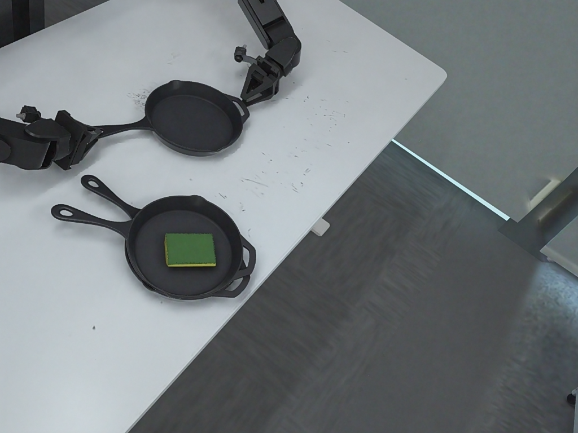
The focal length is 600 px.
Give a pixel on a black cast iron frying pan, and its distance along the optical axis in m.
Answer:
[194,115], 1.400 m

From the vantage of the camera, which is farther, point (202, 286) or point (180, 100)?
point (180, 100)

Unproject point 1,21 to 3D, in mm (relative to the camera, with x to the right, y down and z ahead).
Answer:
(-668, -455, 1396)

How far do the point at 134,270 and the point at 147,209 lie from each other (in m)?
0.134

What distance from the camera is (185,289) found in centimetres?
111.0

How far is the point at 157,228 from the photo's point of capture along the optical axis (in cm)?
116.3

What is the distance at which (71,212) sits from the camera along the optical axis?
108.7 cm

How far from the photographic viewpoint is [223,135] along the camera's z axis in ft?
4.560

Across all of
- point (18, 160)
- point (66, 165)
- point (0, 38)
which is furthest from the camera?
point (0, 38)

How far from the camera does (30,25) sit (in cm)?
148.1

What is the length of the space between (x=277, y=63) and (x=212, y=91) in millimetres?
169

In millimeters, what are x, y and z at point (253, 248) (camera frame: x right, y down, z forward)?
(-70, 62, 1168)

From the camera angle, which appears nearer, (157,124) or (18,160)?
(18,160)

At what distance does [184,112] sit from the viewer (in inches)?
54.97

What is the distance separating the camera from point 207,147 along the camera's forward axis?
4.432 ft

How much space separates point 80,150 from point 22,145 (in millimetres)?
138

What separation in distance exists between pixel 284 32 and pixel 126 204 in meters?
0.613

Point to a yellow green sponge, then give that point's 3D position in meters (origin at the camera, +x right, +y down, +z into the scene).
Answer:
(192, 250), at (-0.182, 0.064, 1.128)

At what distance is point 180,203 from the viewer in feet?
3.906
